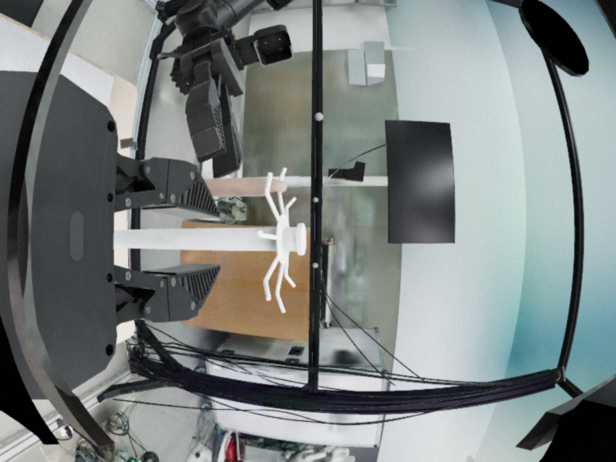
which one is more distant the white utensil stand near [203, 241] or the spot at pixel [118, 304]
the white utensil stand near [203, 241]
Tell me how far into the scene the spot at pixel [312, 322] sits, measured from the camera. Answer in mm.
1067 millimetres
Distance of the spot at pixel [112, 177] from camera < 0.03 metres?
no
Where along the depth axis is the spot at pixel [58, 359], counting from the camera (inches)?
1.7 inches
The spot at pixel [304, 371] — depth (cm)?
170.5 centimetres
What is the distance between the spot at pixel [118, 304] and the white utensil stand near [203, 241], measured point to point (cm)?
12.5 centimetres
